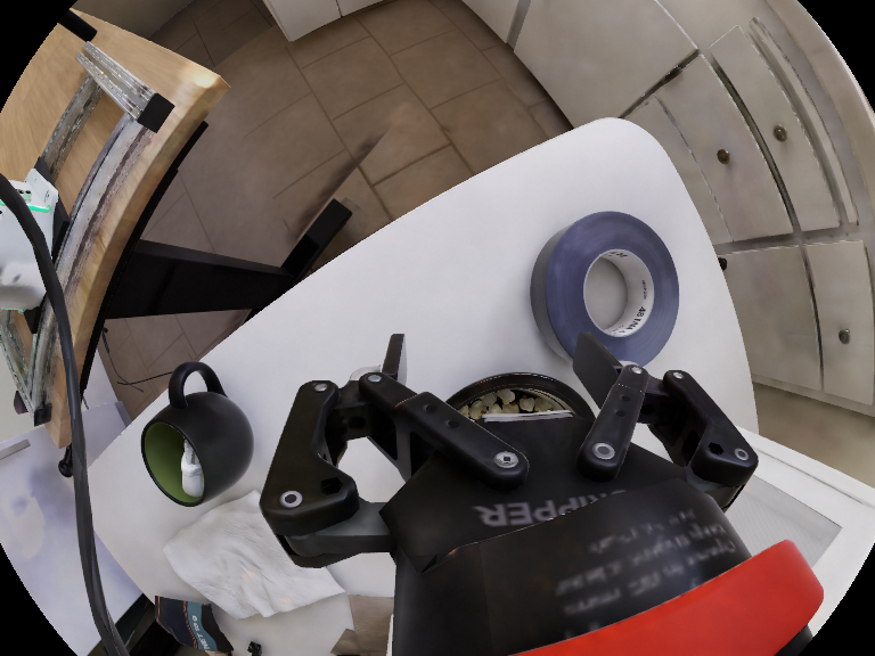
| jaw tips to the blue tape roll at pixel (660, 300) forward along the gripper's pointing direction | 107 mm. |
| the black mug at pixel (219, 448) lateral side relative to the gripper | Left. |
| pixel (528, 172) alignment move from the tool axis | Right by 69 mm, up by 97 mm. |
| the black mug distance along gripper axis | 25 mm. |
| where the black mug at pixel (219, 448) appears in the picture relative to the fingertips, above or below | Below. |
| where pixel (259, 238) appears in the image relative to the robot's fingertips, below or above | Above. |
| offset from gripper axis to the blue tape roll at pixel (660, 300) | Right by 192 mm, down by 12 mm. |
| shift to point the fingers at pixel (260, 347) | Left by 212 mm, down by 73 mm. |
